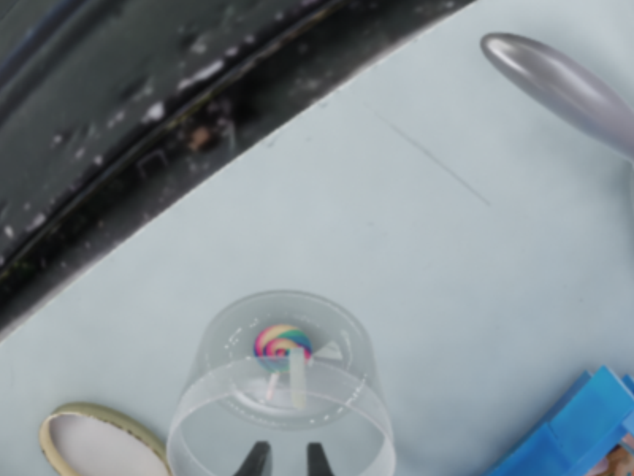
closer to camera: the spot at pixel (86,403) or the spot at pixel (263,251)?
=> spot at pixel (263,251)
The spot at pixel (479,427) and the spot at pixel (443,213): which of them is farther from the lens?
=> spot at pixel (479,427)
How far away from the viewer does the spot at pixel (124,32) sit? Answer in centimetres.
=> 14.3
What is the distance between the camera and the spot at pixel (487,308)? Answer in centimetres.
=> 19.2
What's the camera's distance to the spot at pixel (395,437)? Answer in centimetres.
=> 21.9
